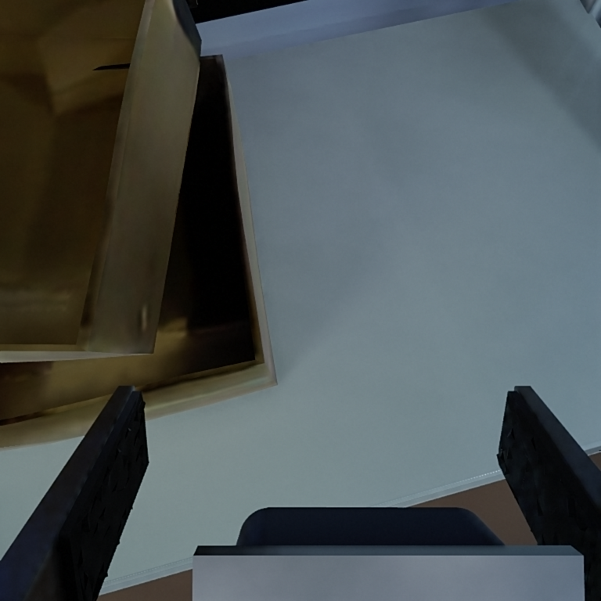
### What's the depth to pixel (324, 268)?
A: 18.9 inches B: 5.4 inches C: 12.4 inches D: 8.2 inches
A

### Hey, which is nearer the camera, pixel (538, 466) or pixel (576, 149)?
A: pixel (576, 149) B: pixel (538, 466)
B

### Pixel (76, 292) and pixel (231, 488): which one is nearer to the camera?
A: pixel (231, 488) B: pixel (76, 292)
B

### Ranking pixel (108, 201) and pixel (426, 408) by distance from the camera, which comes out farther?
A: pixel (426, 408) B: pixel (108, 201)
A

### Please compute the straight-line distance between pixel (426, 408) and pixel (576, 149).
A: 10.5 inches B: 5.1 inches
A

